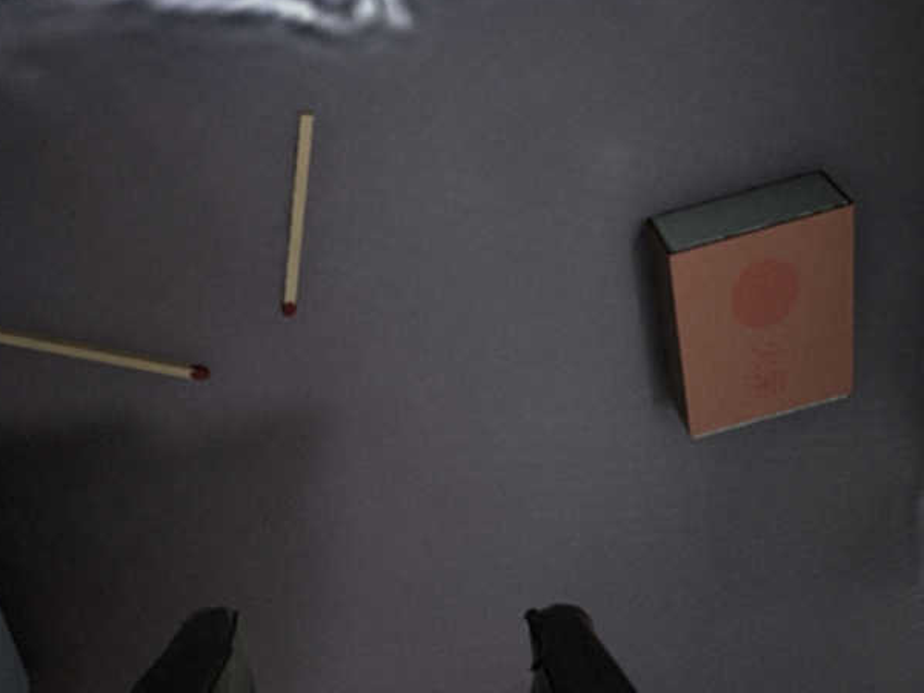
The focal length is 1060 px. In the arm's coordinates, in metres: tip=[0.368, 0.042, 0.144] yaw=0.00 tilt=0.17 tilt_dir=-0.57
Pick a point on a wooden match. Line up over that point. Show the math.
Wooden match: pixel (305, 139)
Going straight down, the gripper lands at: (329, 196)
Offset right in the image ≈ -0.004 m
Offset up in the image ≈ 0.013 m
Image right, in the arm's axes = (cos(yaw), sin(yaw)) = (cos(0.00), sin(0.00)) = (1.000, 0.000)
Image up, in the arm's axes = (-sin(yaw), cos(yaw)) = (0.000, 1.000)
Move = offset right × image right + offset up × image up = -0.004 × (1.000, 0.000) + 0.013 × (0.000, 1.000) = (-0.004, 0.013) m
Goal = tip + move = (0.368, 0.042) + (-0.004, 0.013) = (0.364, 0.055) m
Length of the move = √((-0.004)² + 0.013²) = 0.014 m
Lined up before moving (within 0.02 m)? 0.014 < 0.02, so yes
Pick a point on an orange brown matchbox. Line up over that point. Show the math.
Orange brown matchbox: pixel (781, 314)
Going straight down, the gripper lands at: (329, 196)
Offset right in the image ≈ 0.085 m
Offset up in the image ≈ -0.025 m
Image right, in the arm's axes = (cos(yaw), sin(yaw)) = (cos(0.00), sin(0.00)) = (1.000, 0.000)
Image up, in the arm's axes = (-sin(yaw), cos(yaw)) = (0.000, 1.000)
Move = offset right × image right + offset up × image up = 0.085 × (1.000, 0.000) + (-0.025) × (0.000, 1.000) = (0.085, -0.025) m
Goal = tip + move = (0.368, 0.042) + (0.085, -0.025) = (0.453, 0.017) m
Length of the move = √(0.085² + (-0.025)²) = 0.089 m
Lined up before moving (within 0.02 m)? 0.089 ≥ 0.02, so no
